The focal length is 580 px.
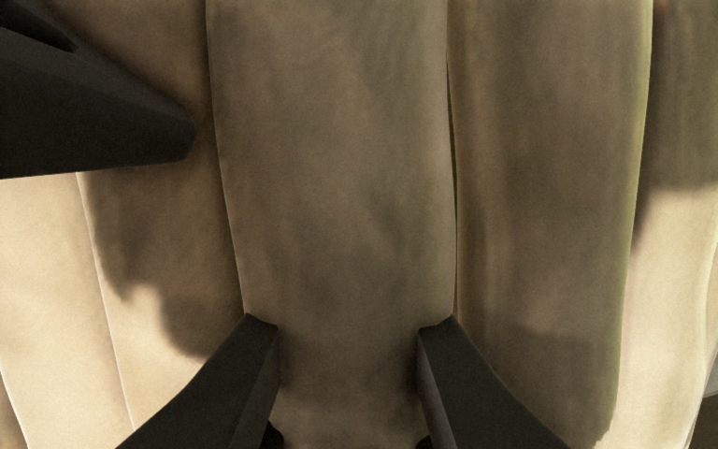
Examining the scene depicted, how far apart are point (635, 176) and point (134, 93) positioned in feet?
0.202

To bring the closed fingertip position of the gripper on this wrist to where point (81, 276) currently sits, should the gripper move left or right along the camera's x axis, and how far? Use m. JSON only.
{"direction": "left", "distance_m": 0.042}

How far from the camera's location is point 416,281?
0.072 metres

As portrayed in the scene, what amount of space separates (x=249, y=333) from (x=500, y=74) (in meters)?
0.044

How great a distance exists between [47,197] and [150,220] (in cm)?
1.8

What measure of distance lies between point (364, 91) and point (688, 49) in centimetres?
5.2

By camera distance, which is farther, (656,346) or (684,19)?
(656,346)

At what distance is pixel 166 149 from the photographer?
68mm

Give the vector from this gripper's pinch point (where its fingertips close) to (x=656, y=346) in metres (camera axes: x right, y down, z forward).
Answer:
(0.055, 0.008, 0.006)

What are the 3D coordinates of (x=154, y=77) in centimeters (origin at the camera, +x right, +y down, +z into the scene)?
(-2.5, -1.8, 7.2)

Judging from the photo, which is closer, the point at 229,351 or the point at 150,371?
the point at 229,351

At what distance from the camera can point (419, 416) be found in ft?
0.268

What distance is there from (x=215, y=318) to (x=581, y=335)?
0.175 ft

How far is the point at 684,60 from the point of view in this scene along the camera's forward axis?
0.084 m

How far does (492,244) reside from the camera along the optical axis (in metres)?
0.078

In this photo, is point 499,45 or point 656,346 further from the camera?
point 656,346

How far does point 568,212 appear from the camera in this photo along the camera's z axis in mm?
73

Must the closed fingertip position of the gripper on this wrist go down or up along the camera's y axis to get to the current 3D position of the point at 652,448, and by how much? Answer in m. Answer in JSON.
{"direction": "down", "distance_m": 0.031}

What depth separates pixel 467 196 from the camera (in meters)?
0.080

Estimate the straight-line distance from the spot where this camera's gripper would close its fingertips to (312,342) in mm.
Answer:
23

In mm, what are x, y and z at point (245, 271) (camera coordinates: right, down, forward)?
(-15, 6, 76)

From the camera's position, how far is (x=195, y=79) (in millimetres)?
72

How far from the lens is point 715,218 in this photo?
9.6cm

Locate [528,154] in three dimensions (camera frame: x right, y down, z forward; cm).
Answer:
(2.1, -0.8, 7.1)

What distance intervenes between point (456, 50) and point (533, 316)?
0.037 meters
